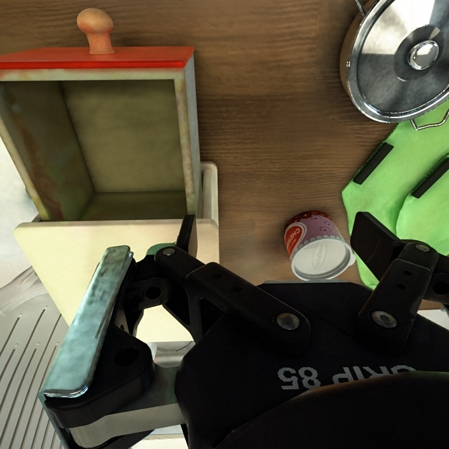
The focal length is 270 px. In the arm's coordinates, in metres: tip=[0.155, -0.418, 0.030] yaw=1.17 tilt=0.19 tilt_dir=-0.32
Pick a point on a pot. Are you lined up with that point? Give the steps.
Pot: pixel (350, 36)
Spot straight below the gripper: (249, 142)
Gap right in the picture ~ 0.071 m
Gap up in the picture ~ 0.086 m
Picture right, in the arm's axes = (cos(yaw), sin(yaw)) = (cos(1.17), sin(1.17)) = (0.390, 0.921)
Picture up, in the arm's axes = (-sin(yaw), cos(yaw)) = (-0.921, 0.390)
Move = gap right * picture right + gap up * picture up = 0.071 * (0.390, 0.921) + 0.086 * (-0.921, 0.390) = (-0.052, 0.099) m
Target = tip + move = (0.155, -0.418) + (-0.052, 0.099) = (0.103, -0.319) m
Length of the move = sqrt((-0.052)**2 + 0.099**2) = 0.112 m
Lined up (within 0.02 m)? 0.112 >= 0.02, so no
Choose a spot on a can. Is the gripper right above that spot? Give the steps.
Can: pixel (301, 224)
Spot straight below the gripper: (249, 142)
Gap right in the picture ~ 0.061 m
Gap up in the picture ~ -0.089 m
Picture right, in the arm's axes = (cos(yaw), sin(yaw)) = (cos(1.17), sin(1.17)) = (0.390, 0.921)
Picture up, in the arm's axes = (-sin(yaw), cos(yaw)) = (-0.921, 0.390)
Move = gap right * picture right + gap up * picture up = 0.061 * (0.390, 0.921) + (-0.089) * (-0.921, 0.390) = (0.106, 0.021) m
Target = tip + move = (0.155, -0.418) + (0.106, 0.021) = (0.261, -0.397) m
Length of the move = sqrt(0.106**2 + 0.021**2) = 0.108 m
Lined up (within 0.02 m)? 0.108 >= 0.02, so no
